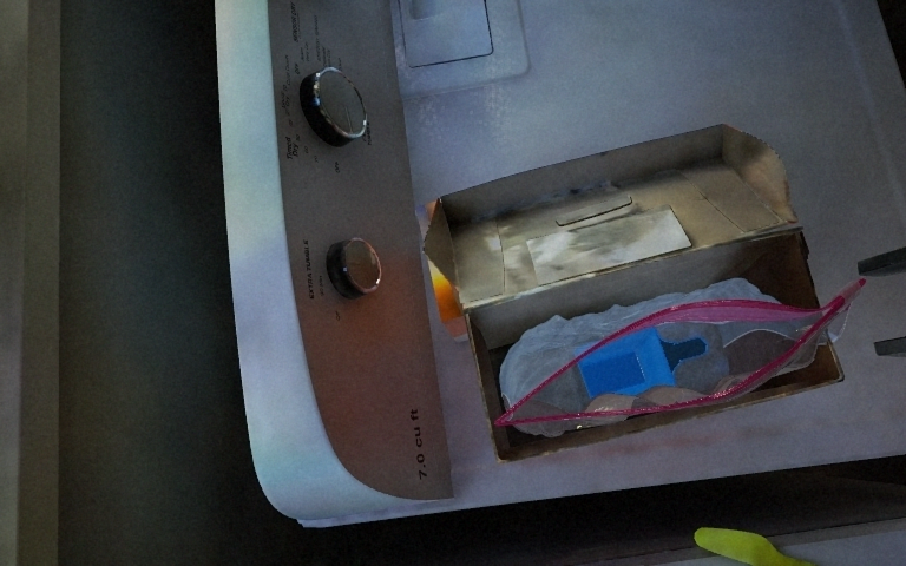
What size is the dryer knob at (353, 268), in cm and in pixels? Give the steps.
Physical span ≈ 4.9 cm
Edge pixels: (344, 240), (362, 295)
Span in pixels = √((362 - 344)² + (295 - 240)²) = 58 px
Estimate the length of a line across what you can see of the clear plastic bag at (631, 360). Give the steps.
Physical span ≈ 23.1 cm
Edge pixels: (500, 387), (848, 316)
Span in pixels = √((848 - 500)² + (387 - 316)²) = 355 px
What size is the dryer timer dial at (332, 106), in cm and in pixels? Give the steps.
Physical span ≈ 6.6 cm
Edge pixels: (313, 72), (352, 140)
Span in pixels = √((352 - 313)² + (140 - 72)²) = 78 px
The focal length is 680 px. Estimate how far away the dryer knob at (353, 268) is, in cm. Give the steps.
Distance = focal length × physical span / span in pixels = 680 × 4.9 / 58 = 57.4 cm
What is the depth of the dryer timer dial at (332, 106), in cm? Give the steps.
Distance = focal length × physical span / span in pixels = 680 × 6.6 / 78 = 57.5 cm
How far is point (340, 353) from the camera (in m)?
0.557
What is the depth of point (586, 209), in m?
0.511
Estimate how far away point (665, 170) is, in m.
0.531
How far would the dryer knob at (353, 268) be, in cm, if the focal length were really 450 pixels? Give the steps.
Distance = focal length × physical span / span in pixels = 450 × 4.9 / 58 = 38.0 cm
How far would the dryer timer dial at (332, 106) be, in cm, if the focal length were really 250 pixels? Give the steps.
Distance = focal length × physical span / span in pixels = 250 × 6.6 / 78 = 21.2 cm
